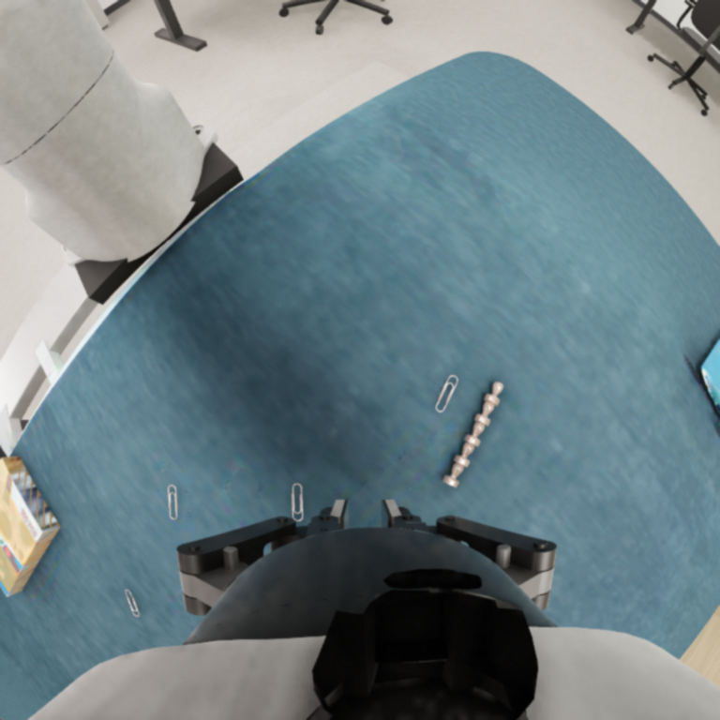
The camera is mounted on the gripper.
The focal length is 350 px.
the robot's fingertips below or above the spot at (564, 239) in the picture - below
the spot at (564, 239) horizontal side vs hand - right
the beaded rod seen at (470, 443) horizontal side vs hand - right
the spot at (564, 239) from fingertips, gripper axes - 7 in right, 8 in up, 2 in forward
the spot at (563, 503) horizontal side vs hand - right
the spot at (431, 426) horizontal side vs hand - right
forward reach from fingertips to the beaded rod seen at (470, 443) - 2 in
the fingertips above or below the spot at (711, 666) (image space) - above
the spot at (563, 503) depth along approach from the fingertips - 2 in
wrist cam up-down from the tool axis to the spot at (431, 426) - 2 in up
